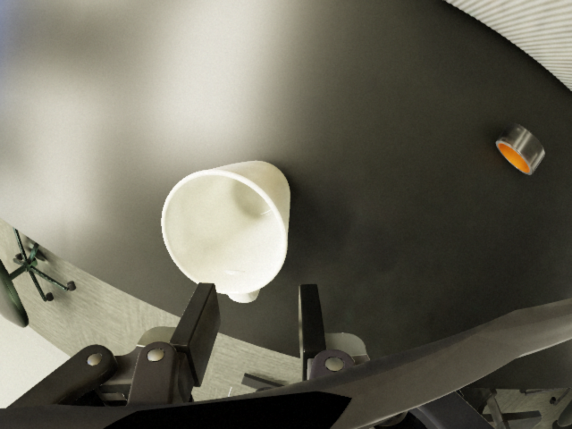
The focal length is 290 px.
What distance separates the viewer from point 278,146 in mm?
255

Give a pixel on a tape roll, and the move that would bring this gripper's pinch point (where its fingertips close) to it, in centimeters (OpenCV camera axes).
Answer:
[531,155], offset (21.8, -8.6, 6.3)

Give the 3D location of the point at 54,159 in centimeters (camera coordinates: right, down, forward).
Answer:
(-31.0, -7.3, 29.3)

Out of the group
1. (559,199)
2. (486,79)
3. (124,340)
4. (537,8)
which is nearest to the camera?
(537,8)

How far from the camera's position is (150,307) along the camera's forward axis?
133.9cm

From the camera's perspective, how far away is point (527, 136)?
0.176m

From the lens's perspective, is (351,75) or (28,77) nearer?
(351,75)

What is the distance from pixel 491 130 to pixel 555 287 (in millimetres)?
251

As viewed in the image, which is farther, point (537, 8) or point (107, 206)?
point (107, 206)

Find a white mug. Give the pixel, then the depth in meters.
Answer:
[231, 220], 0.257 meters

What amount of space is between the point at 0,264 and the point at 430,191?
169.9 centimetres

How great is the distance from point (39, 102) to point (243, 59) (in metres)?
0.297

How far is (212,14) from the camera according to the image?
21.8 cm

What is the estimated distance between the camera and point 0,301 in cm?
97.8

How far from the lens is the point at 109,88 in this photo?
253 mm

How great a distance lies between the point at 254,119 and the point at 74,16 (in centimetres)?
27.8

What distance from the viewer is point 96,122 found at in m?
0.269

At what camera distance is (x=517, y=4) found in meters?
0.117

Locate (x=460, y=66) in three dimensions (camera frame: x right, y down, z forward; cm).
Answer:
(15.9, -13.4, 20.4)
